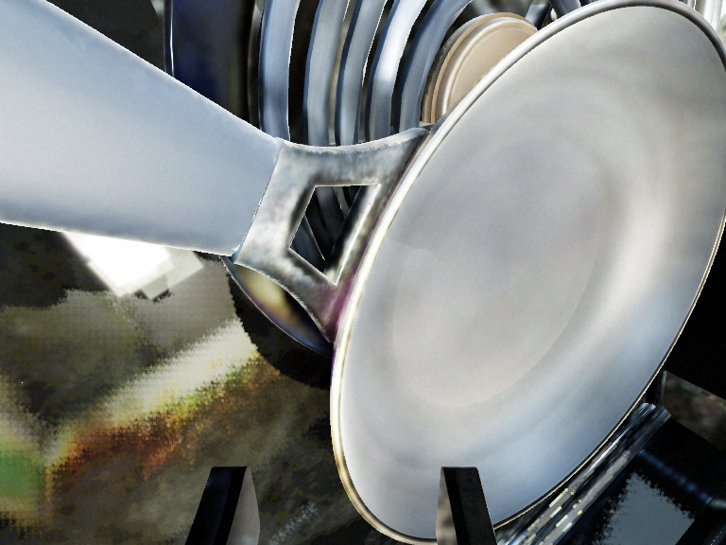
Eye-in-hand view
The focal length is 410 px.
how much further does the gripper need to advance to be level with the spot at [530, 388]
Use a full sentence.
Only counting the approach direction, the spot at [530, 388] is forward of the fingertip plane by 4.5 in.
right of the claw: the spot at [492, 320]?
yep
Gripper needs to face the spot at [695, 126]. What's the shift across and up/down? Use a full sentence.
In its own frame, the gripper should go toward the spot at [695, 126] by 5.6 in to the right and 2.5 in up.
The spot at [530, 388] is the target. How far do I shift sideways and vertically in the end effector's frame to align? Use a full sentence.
The gripper should go 3.8 in to the right and 2.8 in down.
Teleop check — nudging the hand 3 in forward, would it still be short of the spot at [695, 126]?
yep
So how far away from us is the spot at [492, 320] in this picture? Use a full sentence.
Seen from the camera, the spot at [492, 320] lies at a depth of 7.4 in.
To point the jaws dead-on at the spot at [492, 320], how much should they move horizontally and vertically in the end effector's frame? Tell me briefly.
Shift 2.5 in to the right and 0.7 in down.
